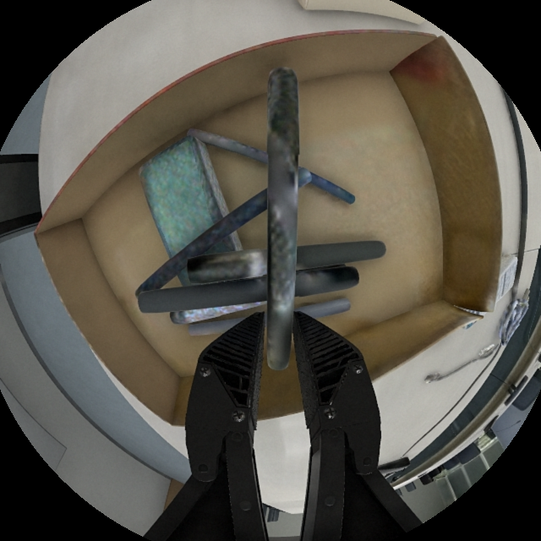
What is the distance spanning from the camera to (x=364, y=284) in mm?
164

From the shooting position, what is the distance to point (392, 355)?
13.4 centimetres

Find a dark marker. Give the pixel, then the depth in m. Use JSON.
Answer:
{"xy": [244, 263], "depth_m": 0.107}

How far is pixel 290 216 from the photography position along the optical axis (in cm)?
8.9

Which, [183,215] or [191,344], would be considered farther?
[191,344]

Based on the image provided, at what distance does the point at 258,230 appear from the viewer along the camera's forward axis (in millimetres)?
149

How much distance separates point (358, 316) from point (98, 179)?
0.818 feet

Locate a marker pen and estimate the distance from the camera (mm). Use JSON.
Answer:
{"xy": [216, 297], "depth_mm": 111}

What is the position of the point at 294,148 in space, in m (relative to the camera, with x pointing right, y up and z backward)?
(0.011, 0.055, -0.080)

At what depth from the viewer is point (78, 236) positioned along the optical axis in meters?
0.133

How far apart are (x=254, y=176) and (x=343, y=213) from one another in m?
0.072

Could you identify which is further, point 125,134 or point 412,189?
point 412,189

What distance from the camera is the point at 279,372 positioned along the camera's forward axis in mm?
172

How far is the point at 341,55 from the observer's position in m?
0.071

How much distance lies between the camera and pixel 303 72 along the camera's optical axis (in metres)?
0.091

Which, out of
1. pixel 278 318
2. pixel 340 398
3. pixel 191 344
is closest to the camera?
pixel 340 398

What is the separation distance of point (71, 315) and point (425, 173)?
1.059ft

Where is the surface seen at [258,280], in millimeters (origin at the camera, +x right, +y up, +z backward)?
(-7, -6, -118)

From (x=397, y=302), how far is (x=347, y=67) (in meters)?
0.212
